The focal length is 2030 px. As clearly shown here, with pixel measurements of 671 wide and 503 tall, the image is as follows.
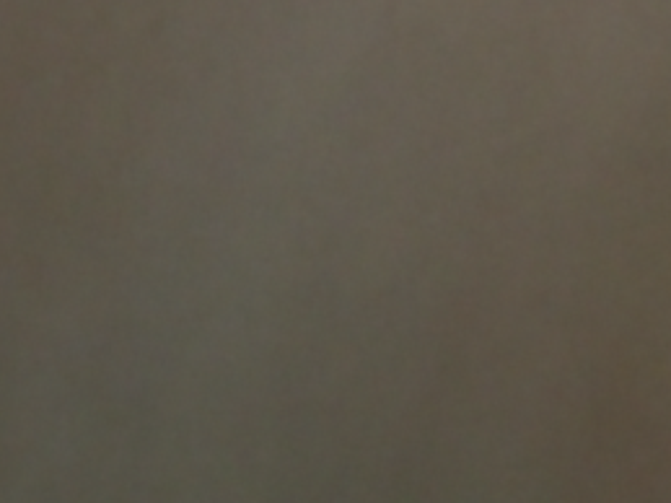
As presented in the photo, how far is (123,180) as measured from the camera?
167mm

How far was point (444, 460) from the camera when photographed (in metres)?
0.164

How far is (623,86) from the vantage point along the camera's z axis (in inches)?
6.40

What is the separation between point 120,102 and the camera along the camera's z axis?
6.57 inches

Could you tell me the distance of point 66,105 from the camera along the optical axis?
167 millimetres

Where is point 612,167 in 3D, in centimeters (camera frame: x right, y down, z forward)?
(2.2, -0.7, 16.3)

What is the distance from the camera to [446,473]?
0.164 meters

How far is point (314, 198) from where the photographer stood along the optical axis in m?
0.165

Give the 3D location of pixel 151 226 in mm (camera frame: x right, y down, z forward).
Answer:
(-15, -2, 167)

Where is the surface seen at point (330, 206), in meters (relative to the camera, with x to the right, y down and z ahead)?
(0.000, -0.004, 0.165)

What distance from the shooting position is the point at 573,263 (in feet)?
0.535

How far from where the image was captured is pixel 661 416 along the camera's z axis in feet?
0.532

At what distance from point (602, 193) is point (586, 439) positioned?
0.020 metres
